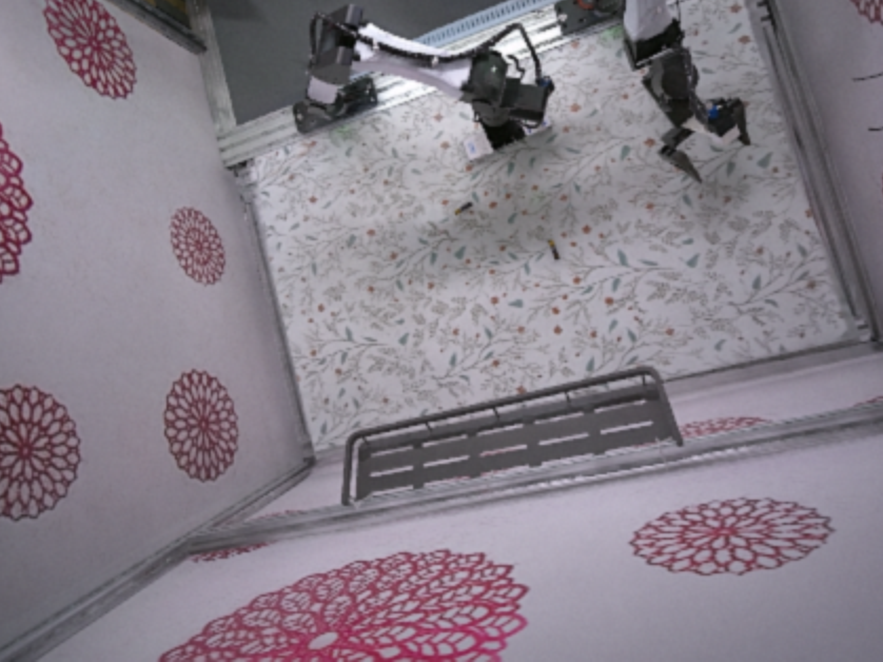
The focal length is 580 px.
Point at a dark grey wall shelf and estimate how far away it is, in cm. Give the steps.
Pixel: (648, 393)
Opposite edges: (499, 398), (511, 467)
Size in the image = sqrt((511 - 499)^2 + (467 - 398)^2) = 70 px
True size ≈ 9.9 cm
Distance = focal length * true size / size in the image = 580 * 9.9 / 70 = 82.0 cm
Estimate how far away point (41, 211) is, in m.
0.885
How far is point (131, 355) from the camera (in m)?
0.984
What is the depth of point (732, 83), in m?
1.119
